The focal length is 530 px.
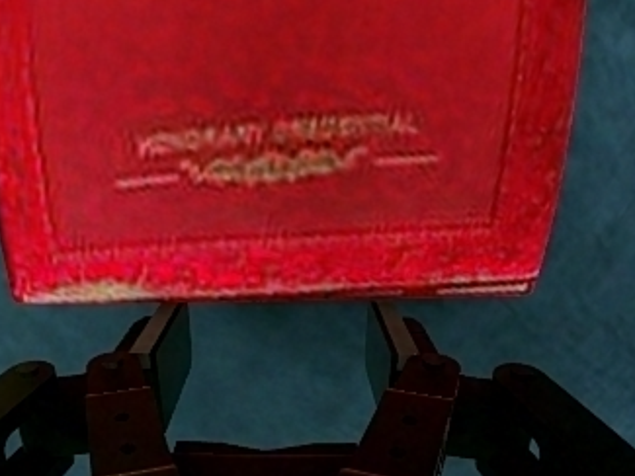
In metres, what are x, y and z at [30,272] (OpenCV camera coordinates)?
(-0.082, 0.009, 0.136)

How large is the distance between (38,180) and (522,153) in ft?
0.419

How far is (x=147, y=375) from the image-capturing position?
0.112 m

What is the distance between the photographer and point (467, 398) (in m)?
0.105

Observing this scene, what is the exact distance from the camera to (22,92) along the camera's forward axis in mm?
116

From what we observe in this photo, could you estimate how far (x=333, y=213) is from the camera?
137mm

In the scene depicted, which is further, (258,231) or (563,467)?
(258,231)

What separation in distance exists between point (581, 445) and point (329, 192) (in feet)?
0.276

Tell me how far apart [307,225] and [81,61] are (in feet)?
0.232

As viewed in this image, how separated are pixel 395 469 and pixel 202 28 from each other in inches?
3.94

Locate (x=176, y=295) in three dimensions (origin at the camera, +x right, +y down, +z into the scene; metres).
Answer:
(-0.039, 0.016, 0.143)

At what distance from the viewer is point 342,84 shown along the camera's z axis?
0.124 m

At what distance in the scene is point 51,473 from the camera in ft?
0.318

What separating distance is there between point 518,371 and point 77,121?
0.117 m

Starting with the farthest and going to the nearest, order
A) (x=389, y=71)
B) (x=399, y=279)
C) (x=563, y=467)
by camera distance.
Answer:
(x=399, y=279) > (x=389, y=71) > (x=563, y=467)

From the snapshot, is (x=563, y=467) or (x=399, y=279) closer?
(x=563, y=467)

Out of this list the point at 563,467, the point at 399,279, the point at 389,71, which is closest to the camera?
the point at 563,467

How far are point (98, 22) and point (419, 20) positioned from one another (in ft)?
0.247

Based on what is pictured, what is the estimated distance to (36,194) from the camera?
12.7 cm

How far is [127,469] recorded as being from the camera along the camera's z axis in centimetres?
6.6

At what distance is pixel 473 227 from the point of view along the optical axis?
142mm

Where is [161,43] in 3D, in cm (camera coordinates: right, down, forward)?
(-3.6, -4.6, 11.5)
